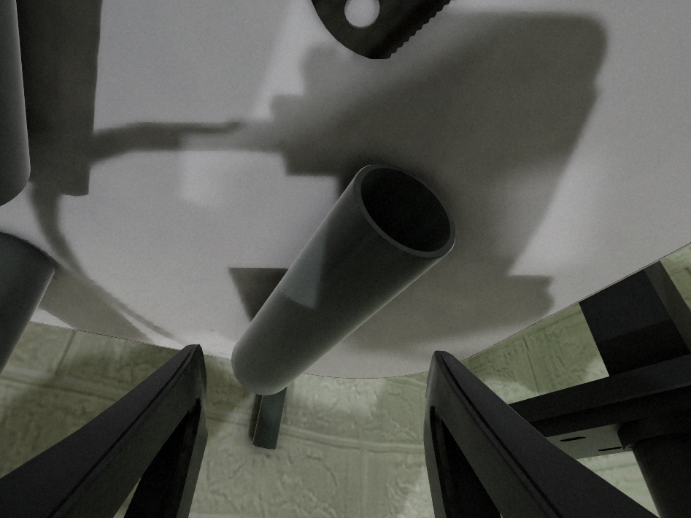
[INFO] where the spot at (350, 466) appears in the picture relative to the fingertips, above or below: Below
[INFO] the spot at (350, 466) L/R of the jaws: Right
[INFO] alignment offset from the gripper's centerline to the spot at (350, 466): Right 3.3 cm and down 32.9 cm
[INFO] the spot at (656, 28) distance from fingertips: 9.5 cm
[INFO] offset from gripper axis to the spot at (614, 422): Right 16.0 cm and down 11.6 cm
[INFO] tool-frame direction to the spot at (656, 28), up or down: Up
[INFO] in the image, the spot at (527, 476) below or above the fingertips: Below
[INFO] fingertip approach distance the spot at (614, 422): 7.4 cm
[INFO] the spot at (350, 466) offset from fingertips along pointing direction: 18.0 cm
